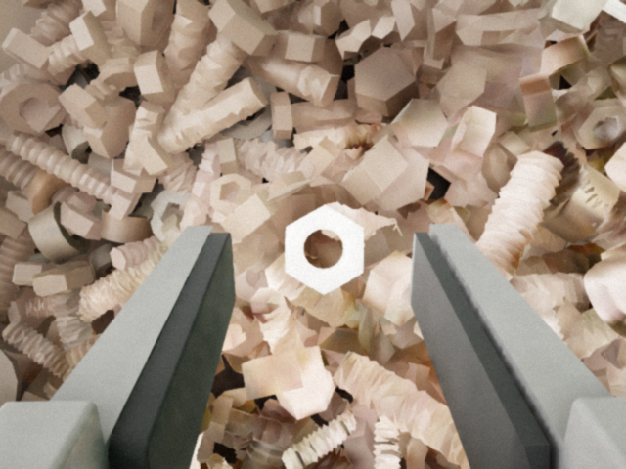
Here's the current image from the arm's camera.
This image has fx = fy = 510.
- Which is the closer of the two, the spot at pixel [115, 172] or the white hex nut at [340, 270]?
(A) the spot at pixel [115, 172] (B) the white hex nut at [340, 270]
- (B) the white hex nut at [340, 270]
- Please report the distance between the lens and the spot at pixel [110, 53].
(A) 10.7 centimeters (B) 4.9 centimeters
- (A) 10.7 centimeters
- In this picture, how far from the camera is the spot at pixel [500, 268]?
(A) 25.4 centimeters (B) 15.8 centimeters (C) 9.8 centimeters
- (C) 9.8 centimeters
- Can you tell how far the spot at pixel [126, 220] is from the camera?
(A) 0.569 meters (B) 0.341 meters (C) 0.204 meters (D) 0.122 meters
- (D) 0.122 meters
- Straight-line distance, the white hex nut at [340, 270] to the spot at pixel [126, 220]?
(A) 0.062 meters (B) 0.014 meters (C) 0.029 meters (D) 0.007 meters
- (A) 0.062 meters
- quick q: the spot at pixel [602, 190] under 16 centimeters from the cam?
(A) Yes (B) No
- (A) Yes
